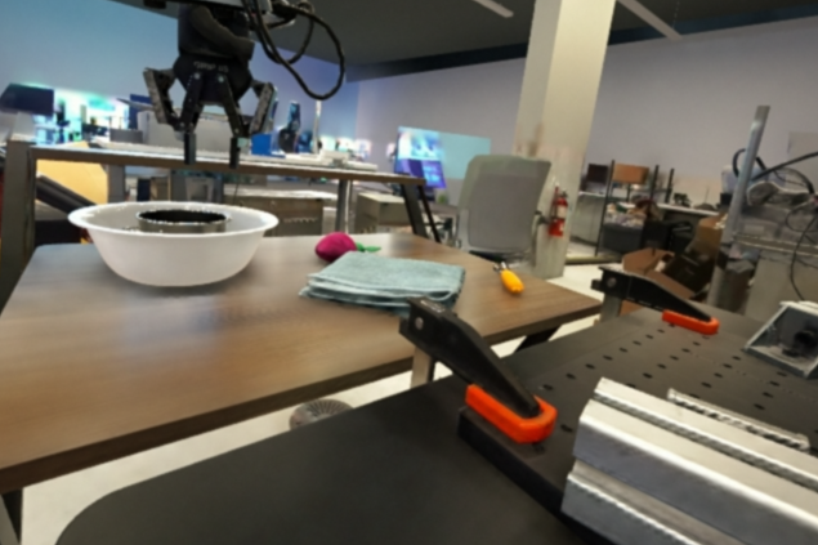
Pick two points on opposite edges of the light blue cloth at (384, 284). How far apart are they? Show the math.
True size ≈ 16.8 cm
Endpoints: (313, 274), (458, 295)
Apparent size = √((458 - 313)² + (295 - 274)²) = 147 px
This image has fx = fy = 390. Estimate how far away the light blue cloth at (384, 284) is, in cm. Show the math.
Distance = focal length × true size / apparent size = 390 × 16.8 / 147 = 44.6 cm
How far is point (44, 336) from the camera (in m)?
0.302
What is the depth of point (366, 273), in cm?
48.6
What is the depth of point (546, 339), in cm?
61.0
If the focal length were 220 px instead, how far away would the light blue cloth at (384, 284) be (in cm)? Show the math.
Distance = focal length × true size / apparent size = 220 × 16.8 / 147 = 25.1 cm
